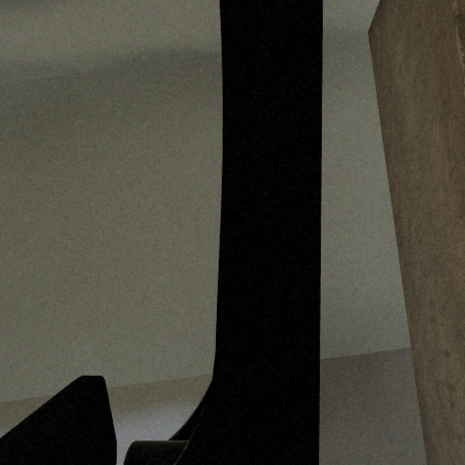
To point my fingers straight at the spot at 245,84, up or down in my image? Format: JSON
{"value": "up"}

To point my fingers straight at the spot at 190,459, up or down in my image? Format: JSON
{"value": "down"}

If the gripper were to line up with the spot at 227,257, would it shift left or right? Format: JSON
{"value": "left"}

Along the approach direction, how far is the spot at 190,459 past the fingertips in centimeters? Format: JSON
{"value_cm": 1.9}

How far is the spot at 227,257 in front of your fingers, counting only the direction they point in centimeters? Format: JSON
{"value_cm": 3.3}

